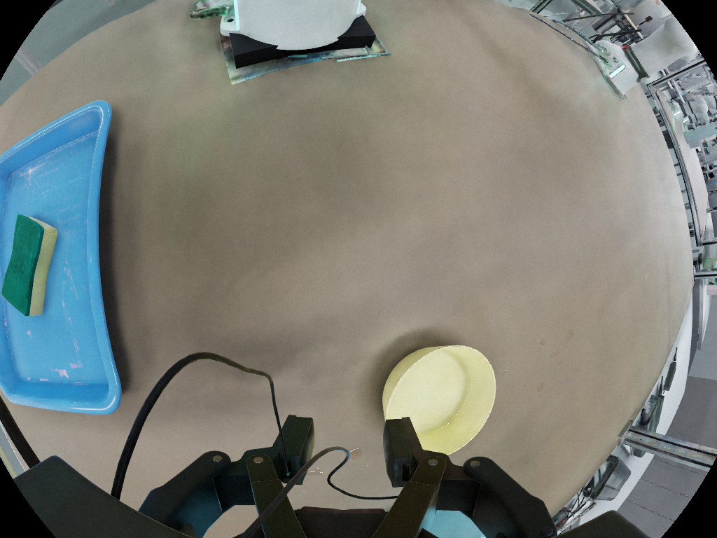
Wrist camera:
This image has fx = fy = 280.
Compare the spot at pixel x=287, y=254 with the spot at pixel x=557, y=396: which one is closer to the camera? Return JSON.
Answer:
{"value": "spot at pixel x=287, y=254"}
Compare the spot at pixel x=437, y=23 with the spot at pixel x=384, y=302: which one is closer to the camera? Return JSON.
Answer:
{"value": "spot at pixel x=384, y=302"}
Compare the spot at pixel x=433, y=242 with the spot at pixel x=255, y=302: which one is closer to the camera? Return JSON.
Answer:
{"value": "spot at pixel x=255, y=302"}
Based on this photo, what's the distance between the spot at pixel x=433, y=242 and the spot at pixel x=437, y=23, in cm? Return JSON.
Answer:
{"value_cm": 37}
